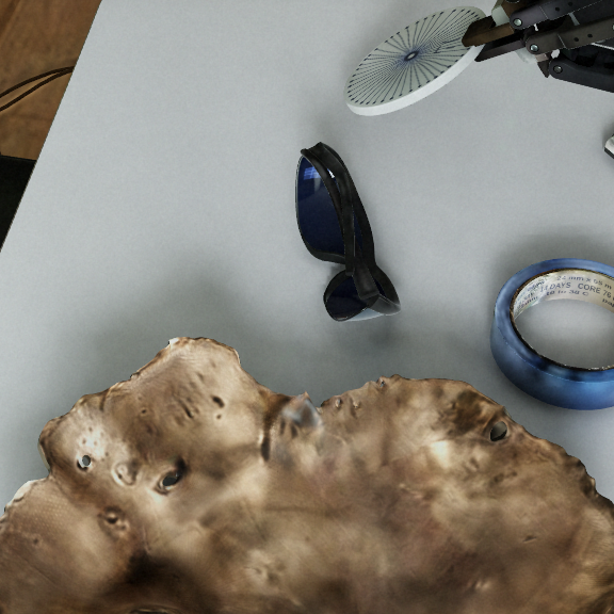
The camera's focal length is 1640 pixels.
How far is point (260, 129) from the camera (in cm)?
107.6
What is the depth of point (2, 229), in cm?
131.4
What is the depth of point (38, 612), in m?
0.779
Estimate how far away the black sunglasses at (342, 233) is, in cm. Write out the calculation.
Real span ≈ 4.2 cm
Edge pixels: (306, 247), (369, 223)
Span in pixels = √((369 − 306)² + (247 − 223)²) = 67 px
Distance = focal length × real span ÷ span in pixels = 1640 × 4.2 ÷ 67 = 102.8 cm
